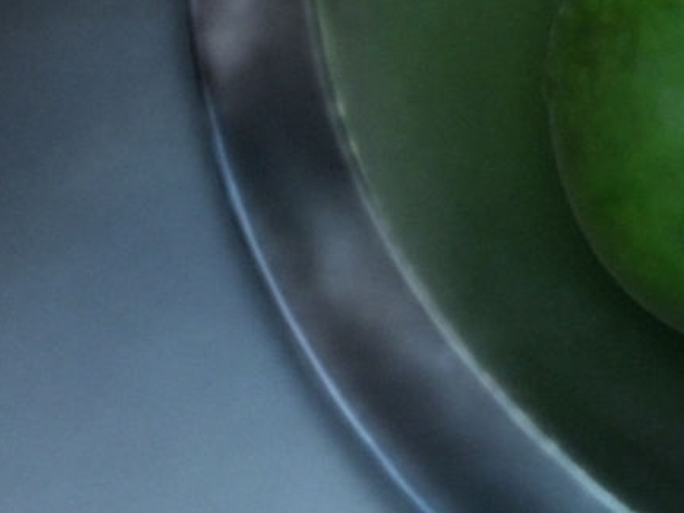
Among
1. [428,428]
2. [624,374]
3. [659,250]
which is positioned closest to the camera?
[428,428]

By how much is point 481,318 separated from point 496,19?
4.7cm

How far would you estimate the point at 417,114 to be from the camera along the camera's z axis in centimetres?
14.0

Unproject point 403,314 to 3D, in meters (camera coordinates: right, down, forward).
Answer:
(0.005, 0.005, 0.098)

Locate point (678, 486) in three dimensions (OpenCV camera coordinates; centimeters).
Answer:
(3.7, 2.5, 12.8)

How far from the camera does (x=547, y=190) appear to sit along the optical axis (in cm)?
15.5

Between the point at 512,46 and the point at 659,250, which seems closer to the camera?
the point at 659,250

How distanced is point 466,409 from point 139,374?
0.03 m

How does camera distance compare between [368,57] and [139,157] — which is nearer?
[139,157]

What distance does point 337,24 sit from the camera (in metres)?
0.12

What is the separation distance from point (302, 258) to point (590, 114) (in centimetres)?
3.7

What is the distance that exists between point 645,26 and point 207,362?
5.1cm

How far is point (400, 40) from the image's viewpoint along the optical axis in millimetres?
140

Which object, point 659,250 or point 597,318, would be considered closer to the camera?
point 659,250

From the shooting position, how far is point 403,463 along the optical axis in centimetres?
9.4

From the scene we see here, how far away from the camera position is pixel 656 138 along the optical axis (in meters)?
0.11

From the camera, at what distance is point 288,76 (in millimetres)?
106

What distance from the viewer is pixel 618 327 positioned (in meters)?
0.15

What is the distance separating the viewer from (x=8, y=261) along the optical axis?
10.5 centimetres

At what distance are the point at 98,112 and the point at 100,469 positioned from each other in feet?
0.11

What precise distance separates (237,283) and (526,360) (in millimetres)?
42

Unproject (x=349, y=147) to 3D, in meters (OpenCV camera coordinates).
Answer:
(0.001, -0.010, 0.104)

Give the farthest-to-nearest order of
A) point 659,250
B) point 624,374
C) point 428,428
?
point 624,374
point 659,250
point 428,428
